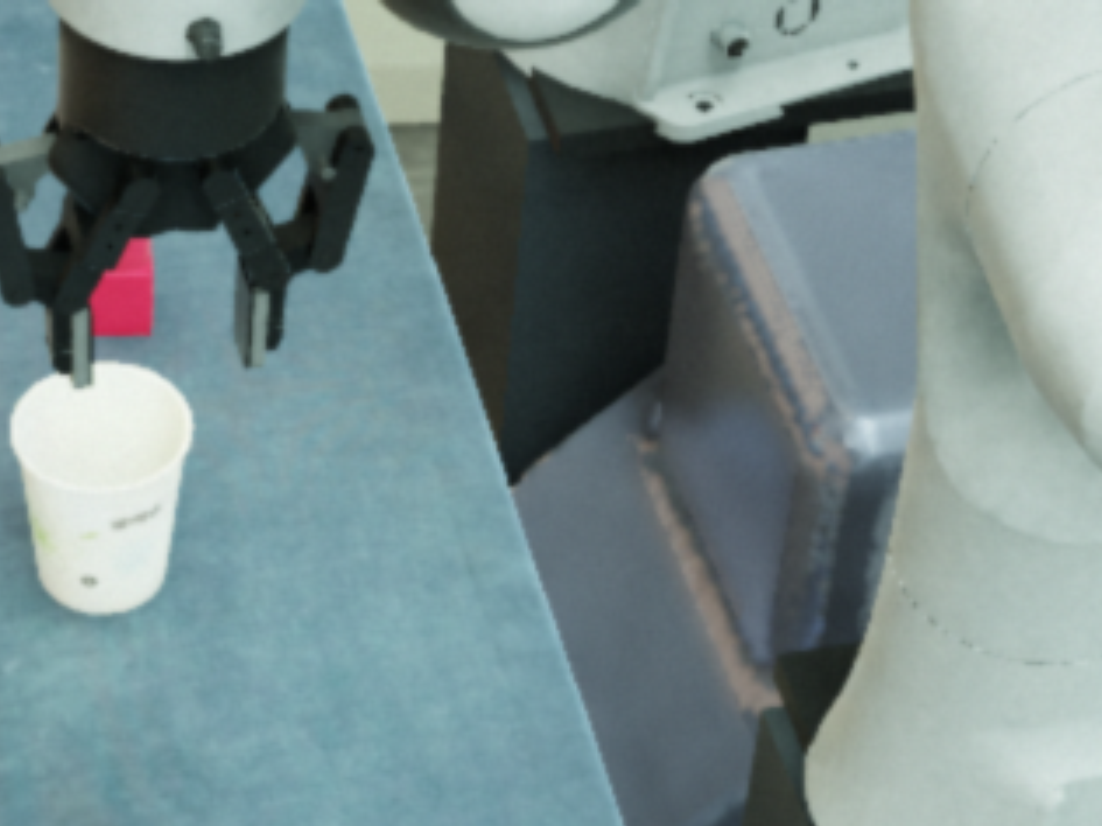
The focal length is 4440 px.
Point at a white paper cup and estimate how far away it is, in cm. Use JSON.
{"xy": [64, 432], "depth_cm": 184.2}
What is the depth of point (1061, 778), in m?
1.693
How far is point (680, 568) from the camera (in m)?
2.101
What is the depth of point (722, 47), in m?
2.051
